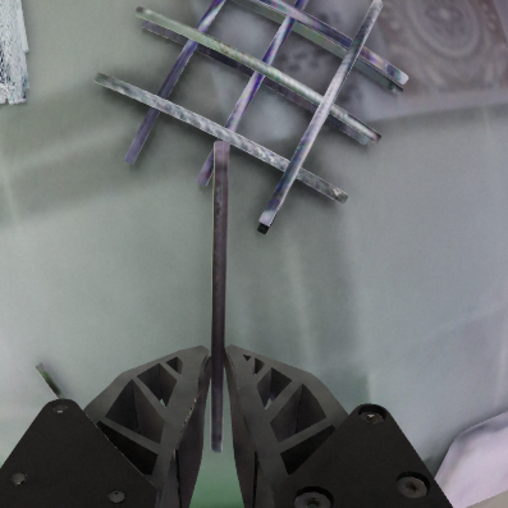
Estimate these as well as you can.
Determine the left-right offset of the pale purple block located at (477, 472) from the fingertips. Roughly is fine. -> Right: 18cm.
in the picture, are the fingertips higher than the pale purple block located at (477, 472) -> Yes.
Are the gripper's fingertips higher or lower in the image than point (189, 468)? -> Higher.
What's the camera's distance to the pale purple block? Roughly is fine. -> Around 18cm.
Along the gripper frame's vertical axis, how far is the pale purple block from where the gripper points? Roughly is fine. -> Down: 13cm.
